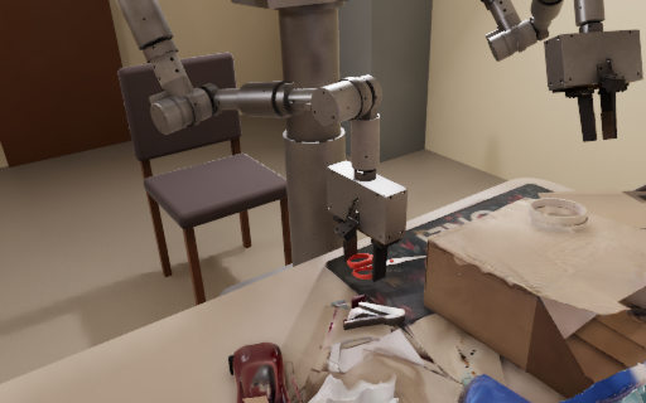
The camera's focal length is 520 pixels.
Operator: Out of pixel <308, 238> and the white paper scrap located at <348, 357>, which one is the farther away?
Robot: pixel <308, 238>
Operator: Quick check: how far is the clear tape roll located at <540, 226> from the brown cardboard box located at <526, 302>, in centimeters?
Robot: 17.2 cm
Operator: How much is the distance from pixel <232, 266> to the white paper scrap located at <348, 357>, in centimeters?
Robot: 164.0 cm
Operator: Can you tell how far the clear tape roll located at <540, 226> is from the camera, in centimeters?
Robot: 80.1 cm
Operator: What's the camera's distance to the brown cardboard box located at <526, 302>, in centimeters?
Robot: 67.5 cm
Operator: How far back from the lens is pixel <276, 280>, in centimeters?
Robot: 93.8 cm
